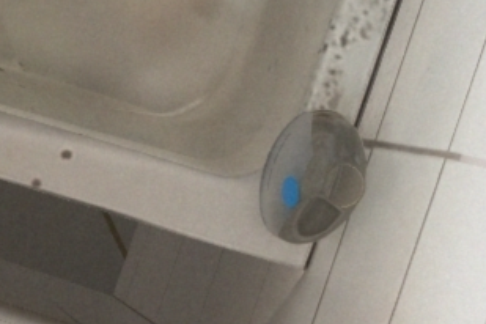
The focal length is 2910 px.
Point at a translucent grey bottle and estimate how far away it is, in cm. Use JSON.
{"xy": [332, 161], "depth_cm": 181.9}
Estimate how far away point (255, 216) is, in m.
1.98
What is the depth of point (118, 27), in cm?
224.8
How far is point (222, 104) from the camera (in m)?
2.20
